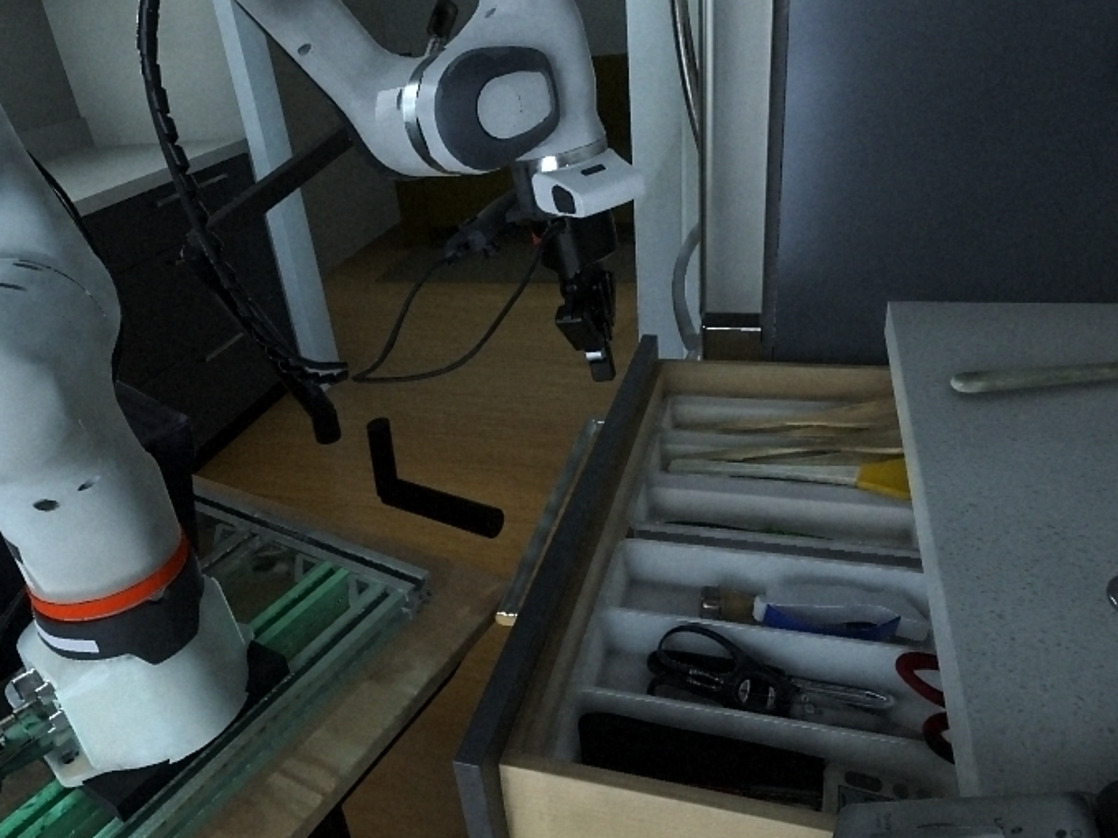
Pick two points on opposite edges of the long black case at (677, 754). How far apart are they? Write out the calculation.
Actual size ≈ 17.3 cm
Opposite edges: (579, 735), (822, 783)
Size in the image = √((822 - 579)² + (783 - 735)²) = 248 px
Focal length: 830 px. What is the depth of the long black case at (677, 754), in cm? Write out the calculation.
Distance from the camera = focal length × actual size / size in the image = 830 × 17.3 / 248 = 57.9 cm
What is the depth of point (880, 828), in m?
0.40
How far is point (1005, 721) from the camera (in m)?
0.44
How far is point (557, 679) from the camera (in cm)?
62.5
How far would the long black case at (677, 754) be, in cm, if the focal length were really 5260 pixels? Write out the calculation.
Distance from the camera = focal length × actual size / size in the image = 5260 × 17.3 / 248 = 366.9 cm
